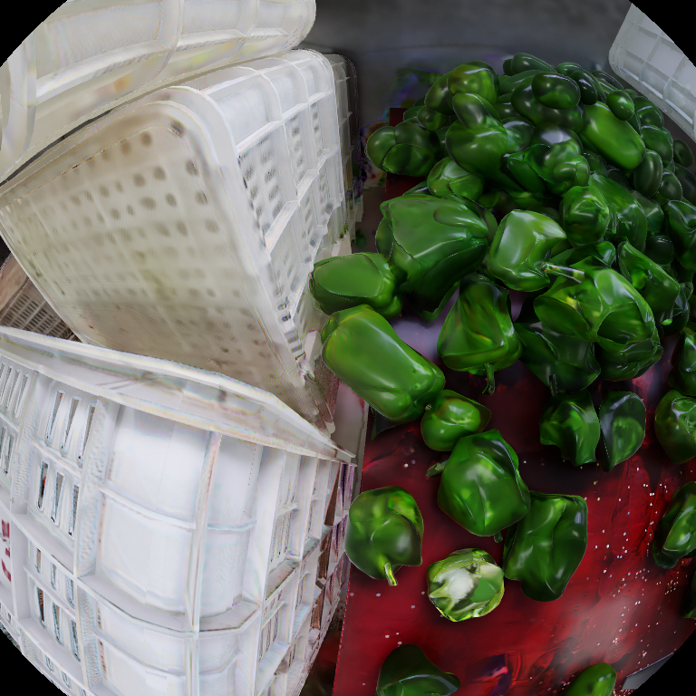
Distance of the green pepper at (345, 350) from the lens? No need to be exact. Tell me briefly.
Approximately 27 cm.
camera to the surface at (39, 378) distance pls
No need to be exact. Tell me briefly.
About 10 cm from the camera.
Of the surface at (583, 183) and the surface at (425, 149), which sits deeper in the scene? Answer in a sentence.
It would be the surface at (425, 149).
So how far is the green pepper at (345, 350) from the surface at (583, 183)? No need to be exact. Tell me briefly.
Looks like 35 cm.
